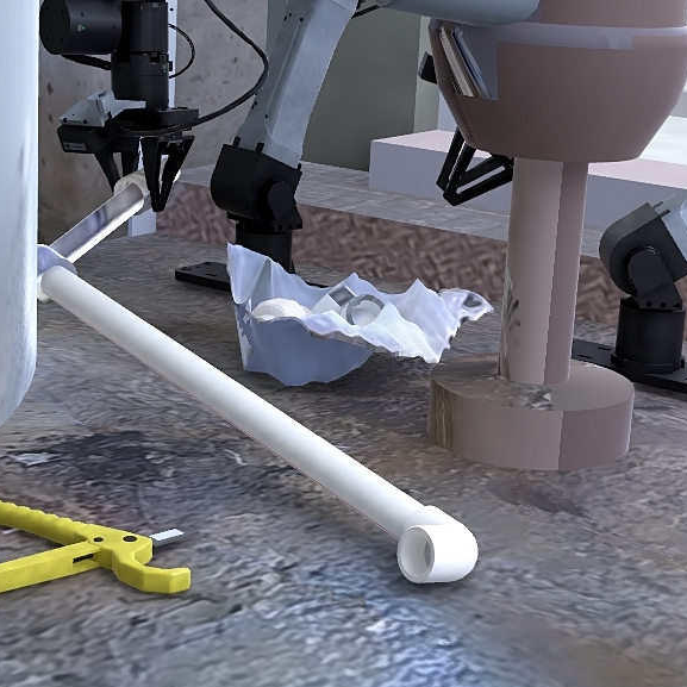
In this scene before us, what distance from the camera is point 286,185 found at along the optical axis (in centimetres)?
179.1

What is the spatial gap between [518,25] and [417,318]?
382mm

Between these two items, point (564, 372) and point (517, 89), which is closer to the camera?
point (517, 89)

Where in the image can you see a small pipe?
[123,203]

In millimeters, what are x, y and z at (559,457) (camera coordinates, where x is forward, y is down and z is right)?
(1352, 91, 171)

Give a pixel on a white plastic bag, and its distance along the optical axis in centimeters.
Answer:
(256, 276), 163.2 centimeters

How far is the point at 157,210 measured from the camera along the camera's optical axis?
170.3 centimetres

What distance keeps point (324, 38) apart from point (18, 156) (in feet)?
3.58

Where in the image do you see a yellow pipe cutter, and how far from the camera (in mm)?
[17,574], 1071 mm

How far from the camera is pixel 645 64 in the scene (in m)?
1.26

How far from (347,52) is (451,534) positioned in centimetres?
126.6

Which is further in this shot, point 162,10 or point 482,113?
point 162,10

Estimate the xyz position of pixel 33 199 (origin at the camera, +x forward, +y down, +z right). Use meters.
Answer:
(0.803, -0.068, -0.146)

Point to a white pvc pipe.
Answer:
(449, 550)

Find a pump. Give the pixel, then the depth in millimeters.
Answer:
(519, 79), 1266 millimeters

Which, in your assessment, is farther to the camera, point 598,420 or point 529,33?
point 598,420

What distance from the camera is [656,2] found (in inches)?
49.77

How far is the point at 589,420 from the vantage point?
4.438 feet

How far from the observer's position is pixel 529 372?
1.39 meters

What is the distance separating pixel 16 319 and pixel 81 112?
898mm

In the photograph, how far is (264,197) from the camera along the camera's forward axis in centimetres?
178.2

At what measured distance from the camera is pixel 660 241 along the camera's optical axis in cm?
155.2
